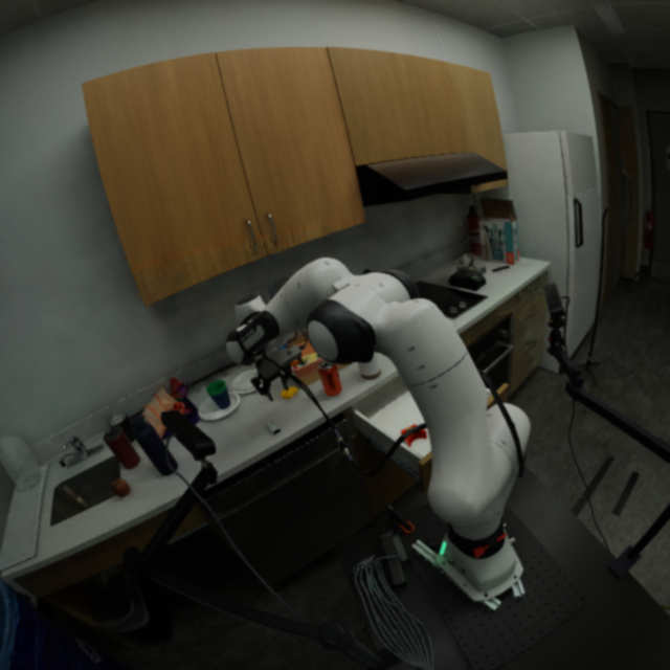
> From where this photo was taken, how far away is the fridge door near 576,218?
163.0 centimetres.
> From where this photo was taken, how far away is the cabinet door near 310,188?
115.4 centimetres.
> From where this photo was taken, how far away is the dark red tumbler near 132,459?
100.3 centimetres.
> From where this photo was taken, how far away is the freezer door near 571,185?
153.5 centimetres.
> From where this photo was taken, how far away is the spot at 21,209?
83.5 centimetres.
